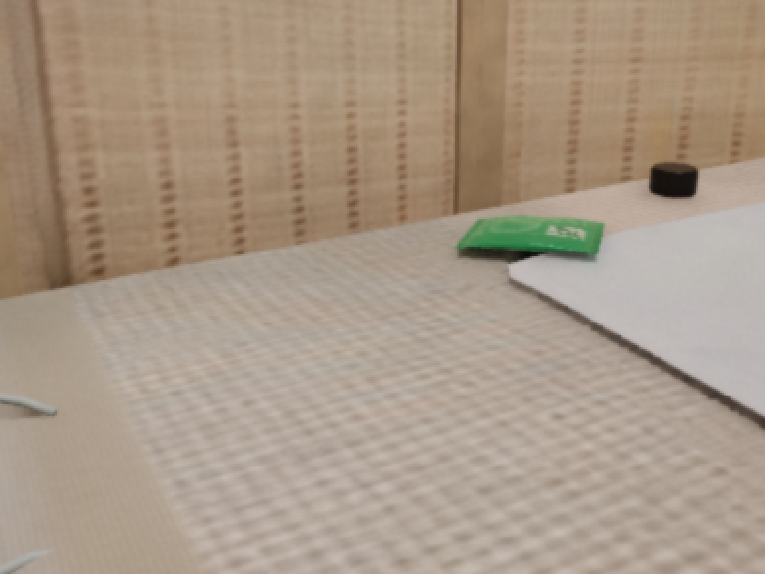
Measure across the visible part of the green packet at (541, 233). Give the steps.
Actual span ≈ 8.8 cm
Endpoints: (469, 230), (601, 237)
Span in the image = sqrt((601 - 469)^2 + (237 - 230)^2) = 132 px
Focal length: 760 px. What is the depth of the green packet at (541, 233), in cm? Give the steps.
Depth = focal length * actual span / span in the image = 760 * 8.8 / 132 = 50.7 cm
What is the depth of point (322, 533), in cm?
26.6
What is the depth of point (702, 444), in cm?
30.5
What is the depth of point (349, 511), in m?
0.277
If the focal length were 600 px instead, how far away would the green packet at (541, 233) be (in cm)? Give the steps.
Depth = focal length * actual span / span in the image = 600 * 8.8 / 132 = 40.0 cm
